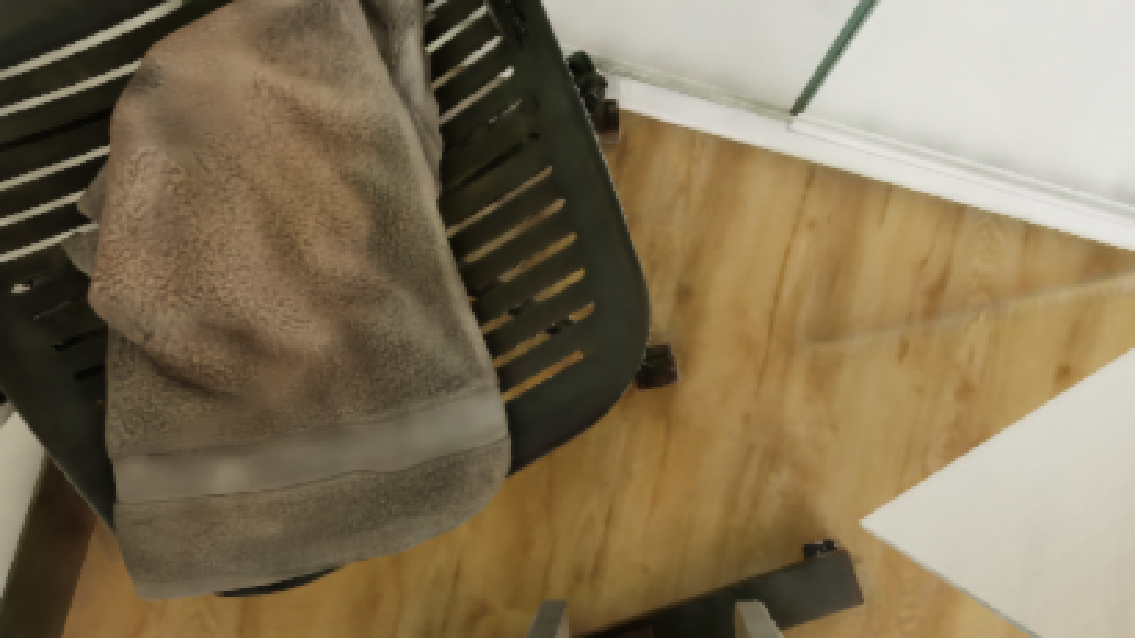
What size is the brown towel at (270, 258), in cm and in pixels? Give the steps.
Real size ≈ 36.6 cm
Edges: (226, 5), (326, 568)
Size in pixels = √((326 − 226)² + (568 − 5)²) = 572 px
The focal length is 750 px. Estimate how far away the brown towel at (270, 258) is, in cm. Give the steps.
Depth = focal length × real size / size in pixels = 750 × 36.6 / 572 = 48.0 cm
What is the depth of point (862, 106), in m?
1.030
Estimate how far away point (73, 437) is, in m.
0.495
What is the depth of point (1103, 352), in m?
1.036
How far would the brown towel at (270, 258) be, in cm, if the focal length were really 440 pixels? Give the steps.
Depth = focal length × real size / size in pixels = 440 × 36.6 / 572 = 28.2 cm
